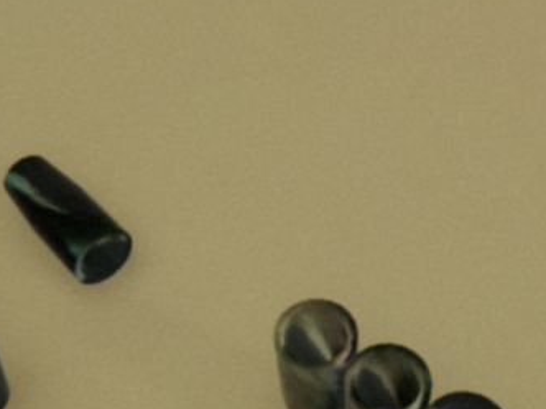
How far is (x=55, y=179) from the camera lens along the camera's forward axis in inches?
14.26

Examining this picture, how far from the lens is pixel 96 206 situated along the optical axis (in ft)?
1.17

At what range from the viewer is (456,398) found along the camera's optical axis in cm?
26.4

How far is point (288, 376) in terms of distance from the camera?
28.1 cm

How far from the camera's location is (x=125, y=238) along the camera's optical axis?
0.35m

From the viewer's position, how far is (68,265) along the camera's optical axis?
0.35 metres

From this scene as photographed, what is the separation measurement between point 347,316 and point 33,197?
0.14 metres

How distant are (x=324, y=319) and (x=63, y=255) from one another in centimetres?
10.6

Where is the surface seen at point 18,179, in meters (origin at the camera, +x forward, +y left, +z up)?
(0.366, 0.092, 0.009)

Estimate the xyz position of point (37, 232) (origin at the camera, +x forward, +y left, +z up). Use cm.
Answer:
(35.9, 8.4, -1.0)

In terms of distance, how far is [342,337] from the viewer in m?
0.29

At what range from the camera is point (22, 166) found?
14.51 inches

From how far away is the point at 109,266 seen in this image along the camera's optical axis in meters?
0.36

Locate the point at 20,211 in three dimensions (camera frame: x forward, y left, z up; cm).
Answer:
(36.7, 9.2, -0.2)

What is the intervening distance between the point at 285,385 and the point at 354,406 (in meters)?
0.03
